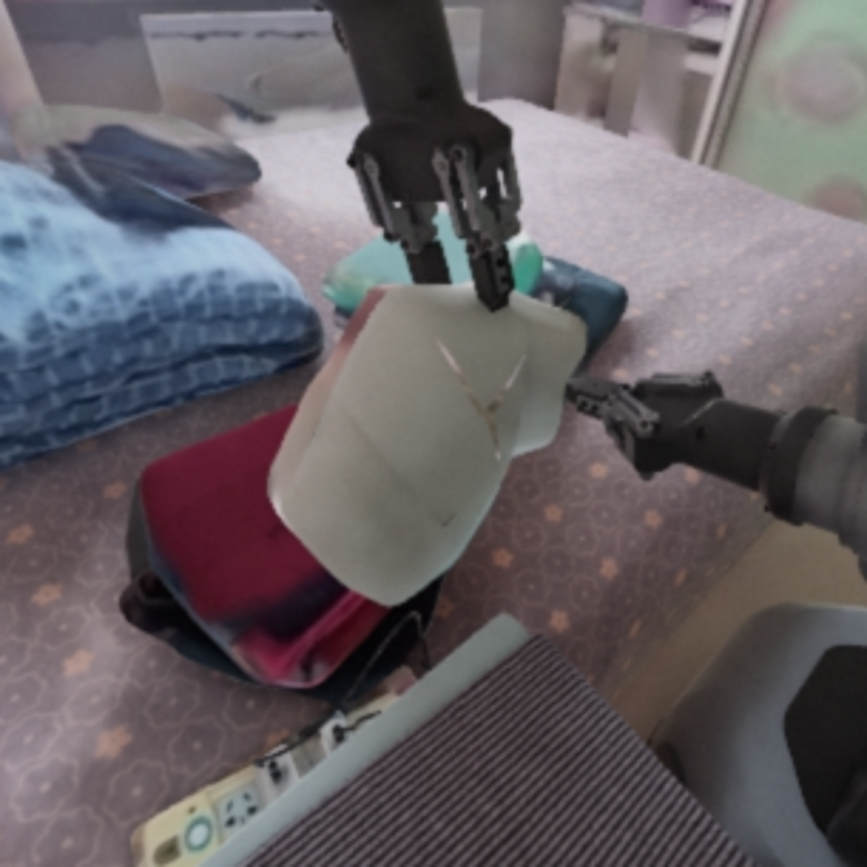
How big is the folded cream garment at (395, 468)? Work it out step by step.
True span: about 17.5 cm
Edge pixels: (331, 574), (492, 312)
Span in the image = sqrt((492 - 331)^2 + (574 - 312)^2) = 308 px
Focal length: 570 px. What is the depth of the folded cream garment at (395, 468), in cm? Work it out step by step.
Depth = focal length * true span / span in the image = 570 * 17.5 / 308 = 32.4 cm
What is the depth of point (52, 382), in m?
0.678
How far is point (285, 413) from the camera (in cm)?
68.1
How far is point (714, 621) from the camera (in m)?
1.163
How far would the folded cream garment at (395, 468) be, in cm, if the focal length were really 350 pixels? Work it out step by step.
Depth = focal length * true span / span in the image = 350 * 17.5 / 308 = 19.9 cm
